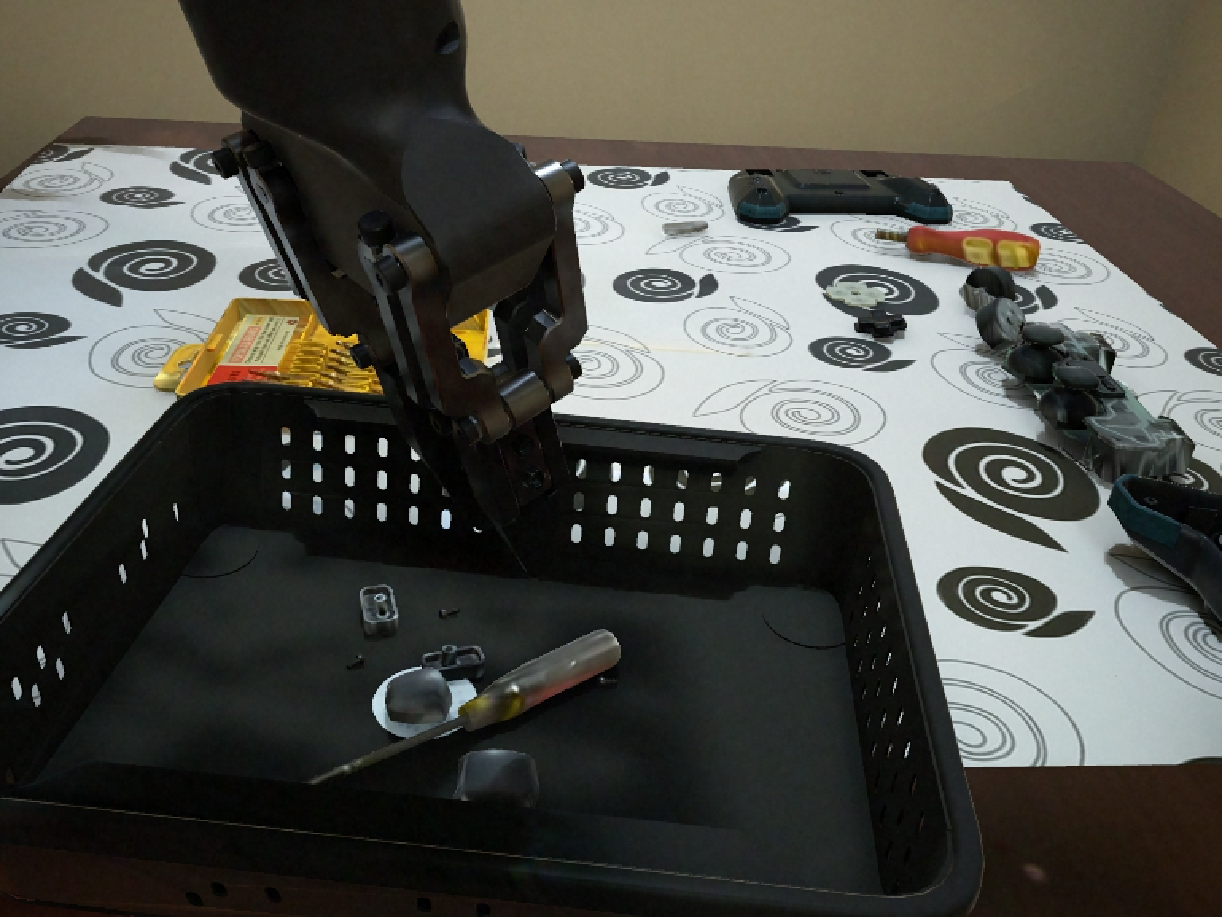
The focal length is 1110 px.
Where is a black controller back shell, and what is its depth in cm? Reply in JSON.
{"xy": [823, 187], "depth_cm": 78.4}
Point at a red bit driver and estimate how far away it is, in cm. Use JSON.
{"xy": [1000, 244], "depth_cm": 68.8}
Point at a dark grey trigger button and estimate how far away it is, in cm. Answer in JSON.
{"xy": [427, 690], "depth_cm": 31.8}
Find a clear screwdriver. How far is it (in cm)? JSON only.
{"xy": [573, 664], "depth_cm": 33.8}
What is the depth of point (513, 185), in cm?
19.9
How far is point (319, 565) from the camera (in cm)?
38.8
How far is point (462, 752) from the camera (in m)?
0.32
